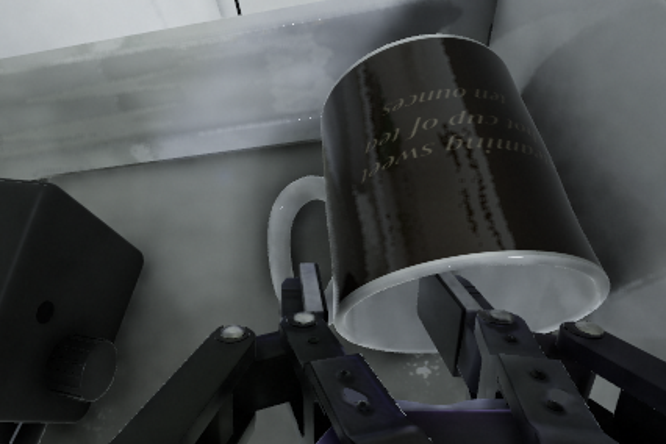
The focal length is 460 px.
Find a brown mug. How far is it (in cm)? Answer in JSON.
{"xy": [471, 182], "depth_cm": 13.7}
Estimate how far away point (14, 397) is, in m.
0.167
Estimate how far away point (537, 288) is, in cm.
17.8
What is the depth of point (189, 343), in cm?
22.0
